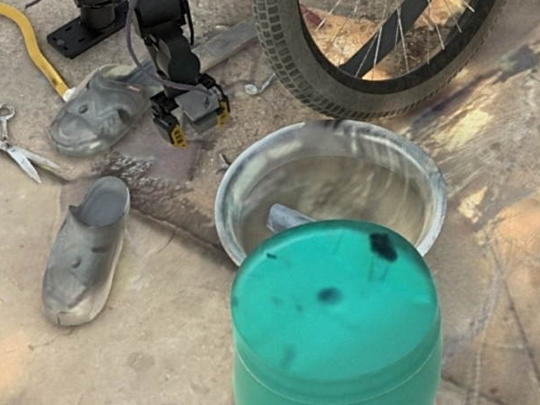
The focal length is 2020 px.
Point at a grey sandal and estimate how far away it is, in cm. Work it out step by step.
Pixel: (92, 247)
Edge pixels: (54, 241), (117, 259)
Span in the image = √((117 - 54)² + (259 - 241)²) = 66 px
True span ≈ 11.3 cm
Depth = focal length · true span / span in the image = 2020 · 11.3 / 66 = 345.8 cm
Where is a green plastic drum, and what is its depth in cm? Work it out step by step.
Pixel: (339, 290)
Edge pixels: (234, 355), (442, 350)
Span in the image = √((442 - 234)² + (355 - 350)²) = 208 px
True span ≈ 31.3 cm
Depth = focal length · true span / span in the image = 2020 · 31.3 / 208 = 304.0 cm
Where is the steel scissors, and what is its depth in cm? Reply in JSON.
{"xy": [14, 151], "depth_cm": 357.7}
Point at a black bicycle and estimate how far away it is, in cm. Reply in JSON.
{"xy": [340, 85], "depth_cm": 342.3}
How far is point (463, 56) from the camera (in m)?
3.64
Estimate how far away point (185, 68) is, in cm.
324.8
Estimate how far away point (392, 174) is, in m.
3.46
